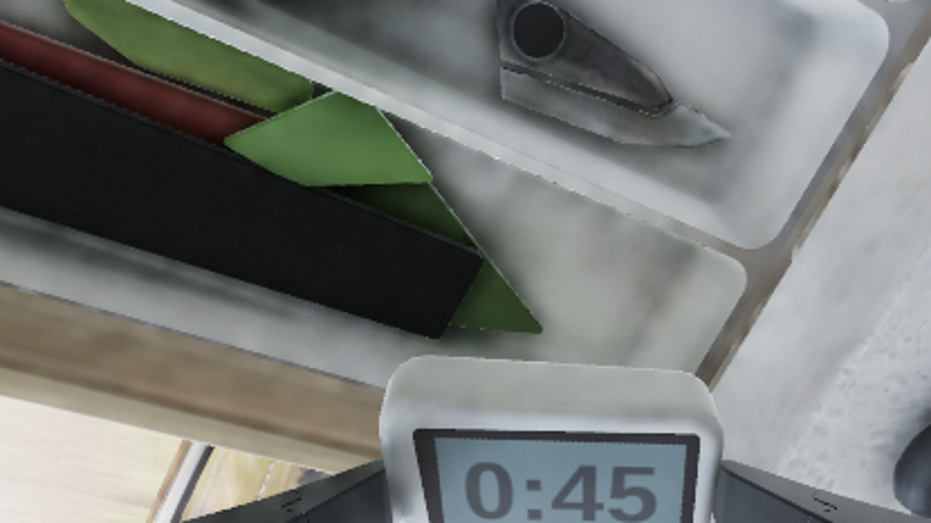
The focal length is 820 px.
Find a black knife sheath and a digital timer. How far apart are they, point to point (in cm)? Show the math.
Black knife sheath: pixel (106, 191), depth ≈ 26.5 cm
Digital timer: pixel (494, 468), depth ≈ 17.2 cm
Offset across the image ≈ 15.0 cm
Depth offset = 26.5 - 17.2 = 9.3 cm
Total distance = √(offset across the image² + depth offset²) = √(15.0² + 9.3²) = 17.6 cm
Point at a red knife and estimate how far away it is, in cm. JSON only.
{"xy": [106, 79], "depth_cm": 25.8}
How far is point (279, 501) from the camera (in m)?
0.140
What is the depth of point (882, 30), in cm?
27.9
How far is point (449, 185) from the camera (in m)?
0.310
